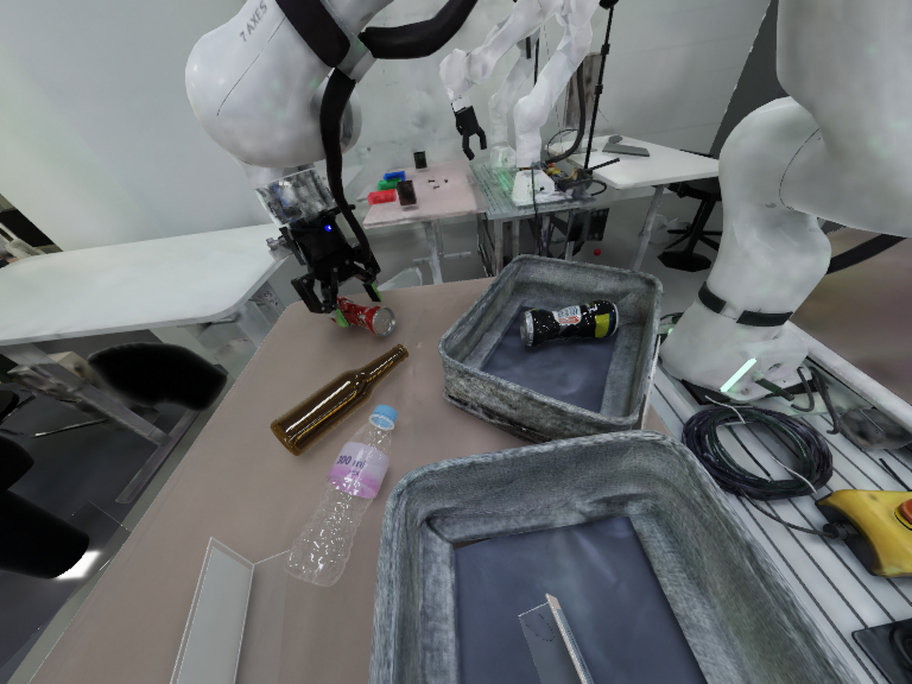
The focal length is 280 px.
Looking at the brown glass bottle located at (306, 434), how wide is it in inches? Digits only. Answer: 2.0
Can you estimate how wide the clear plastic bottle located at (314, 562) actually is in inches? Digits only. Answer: 1.8
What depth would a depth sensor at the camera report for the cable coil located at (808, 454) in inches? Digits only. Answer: 15.4
